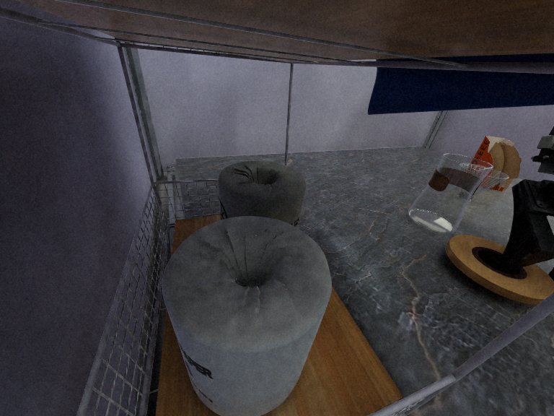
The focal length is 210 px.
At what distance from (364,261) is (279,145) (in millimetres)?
526

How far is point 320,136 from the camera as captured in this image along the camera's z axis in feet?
2.57

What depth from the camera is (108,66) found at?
0.29 meters

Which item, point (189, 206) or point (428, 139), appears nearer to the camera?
point (189, 206)

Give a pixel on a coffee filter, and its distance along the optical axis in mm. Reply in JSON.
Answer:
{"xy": [513, 165], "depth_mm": 563}

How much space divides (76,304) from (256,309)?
11.8cm

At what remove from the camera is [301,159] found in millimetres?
686

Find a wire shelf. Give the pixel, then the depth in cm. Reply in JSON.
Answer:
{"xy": [375, 26], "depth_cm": 6.4}

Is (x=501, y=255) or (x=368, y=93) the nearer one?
(x=501, y=255)

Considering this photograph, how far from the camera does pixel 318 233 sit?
0.36 meters

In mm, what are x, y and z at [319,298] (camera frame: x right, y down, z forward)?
(23, 50, 115)

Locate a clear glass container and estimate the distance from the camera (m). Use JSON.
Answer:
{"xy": [450, 196], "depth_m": 0.370}

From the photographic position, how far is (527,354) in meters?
0.22

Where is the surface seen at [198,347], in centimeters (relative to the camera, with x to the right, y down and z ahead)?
(-3.7, 6.5, 9.7)

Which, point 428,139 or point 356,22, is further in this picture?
point 428,139

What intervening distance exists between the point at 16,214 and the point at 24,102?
6.5cm

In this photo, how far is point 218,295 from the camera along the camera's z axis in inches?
4.39

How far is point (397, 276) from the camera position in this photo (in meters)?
0.30

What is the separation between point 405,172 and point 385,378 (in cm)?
65.6

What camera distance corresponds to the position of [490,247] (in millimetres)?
330
